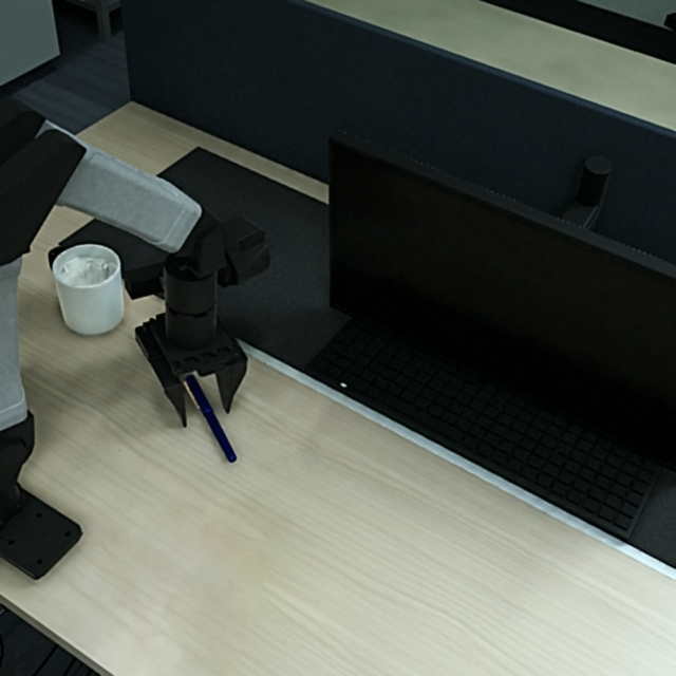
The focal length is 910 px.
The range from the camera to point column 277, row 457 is 41.9 inches.
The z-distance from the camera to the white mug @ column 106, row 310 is 45.5 inches.
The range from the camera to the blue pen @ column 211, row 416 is 42.7 inches.
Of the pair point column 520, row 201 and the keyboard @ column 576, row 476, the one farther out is point column 520, row 201.
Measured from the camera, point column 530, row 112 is 46.6 inches away.
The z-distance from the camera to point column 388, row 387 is 44.7 inches.
